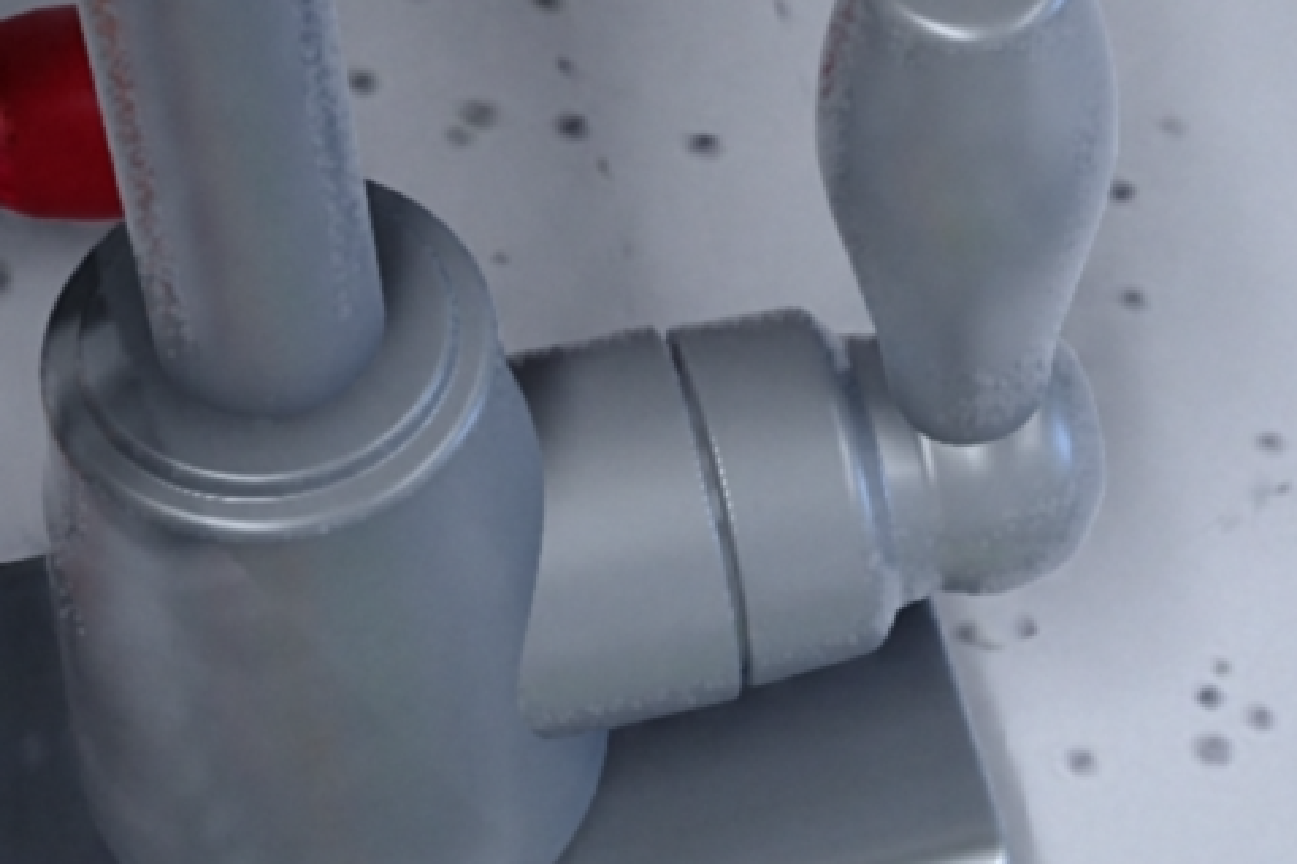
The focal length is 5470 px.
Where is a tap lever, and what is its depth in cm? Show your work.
Location: (992, 199)
Edge pixels: (817, 159), (1114, 159)
Apparent size = 1114 - 817 = 297 px
Real size ≈ 2.1 cm
Depth = focal length × real size / apparent size = 5470 × 2.1 / 297 = 38.7 cm
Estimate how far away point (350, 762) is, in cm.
41.0
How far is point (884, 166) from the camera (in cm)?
38.7
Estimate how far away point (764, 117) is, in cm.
49.8
